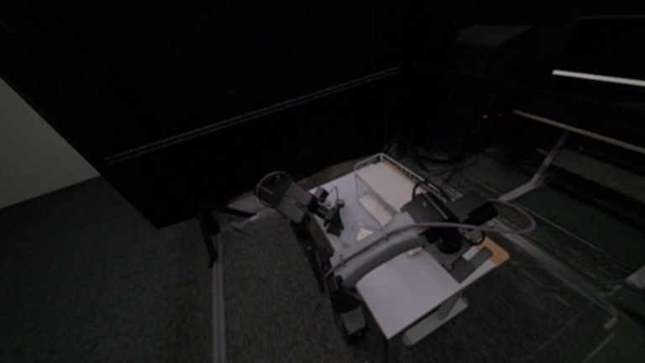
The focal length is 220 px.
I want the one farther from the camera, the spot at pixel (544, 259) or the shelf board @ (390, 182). spot at pixel (544, 259)
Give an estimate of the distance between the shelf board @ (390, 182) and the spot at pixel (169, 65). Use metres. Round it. 1.6
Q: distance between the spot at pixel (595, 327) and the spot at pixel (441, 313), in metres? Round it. 0.8
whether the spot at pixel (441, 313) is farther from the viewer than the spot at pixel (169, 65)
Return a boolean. false
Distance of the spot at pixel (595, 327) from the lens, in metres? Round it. 1.1
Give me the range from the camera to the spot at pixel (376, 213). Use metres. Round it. 1.1
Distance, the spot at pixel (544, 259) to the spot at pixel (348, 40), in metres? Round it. 2.0
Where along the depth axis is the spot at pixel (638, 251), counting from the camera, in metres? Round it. 1.3
